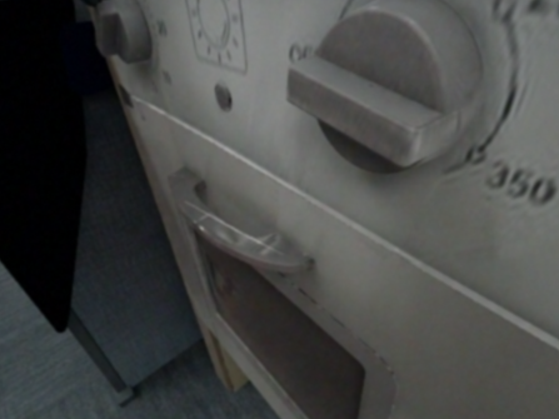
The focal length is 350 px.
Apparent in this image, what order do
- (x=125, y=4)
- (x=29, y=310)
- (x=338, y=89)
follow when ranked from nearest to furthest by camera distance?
(x=338, y=89) < (x=125, y=4) < (x=29, y=310)

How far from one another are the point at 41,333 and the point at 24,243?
461 millimetres

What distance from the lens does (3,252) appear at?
366mm

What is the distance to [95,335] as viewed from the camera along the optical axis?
1.653 ft

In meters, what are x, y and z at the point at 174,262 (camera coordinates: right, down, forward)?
(-0.170, 0.084, 0.545)

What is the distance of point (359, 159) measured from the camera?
0.098 metres

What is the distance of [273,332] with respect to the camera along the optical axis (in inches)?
10.34

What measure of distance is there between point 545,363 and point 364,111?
0.082 meters

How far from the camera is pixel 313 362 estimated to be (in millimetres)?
227

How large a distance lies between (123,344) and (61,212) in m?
0.268

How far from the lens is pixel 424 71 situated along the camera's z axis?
0.240 ft

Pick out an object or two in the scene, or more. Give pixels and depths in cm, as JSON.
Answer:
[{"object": "oven knob", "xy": [365, 78], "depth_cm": 8.4}]

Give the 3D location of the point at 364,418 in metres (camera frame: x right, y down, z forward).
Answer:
(0.047, 0.116, 0.195)

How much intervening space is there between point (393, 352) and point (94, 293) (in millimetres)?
452

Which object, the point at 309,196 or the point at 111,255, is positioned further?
the point at 111,255

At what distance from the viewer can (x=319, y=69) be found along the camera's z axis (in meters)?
0.087

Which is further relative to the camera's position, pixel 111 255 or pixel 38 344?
pixel 38 344

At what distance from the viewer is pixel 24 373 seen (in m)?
0.642
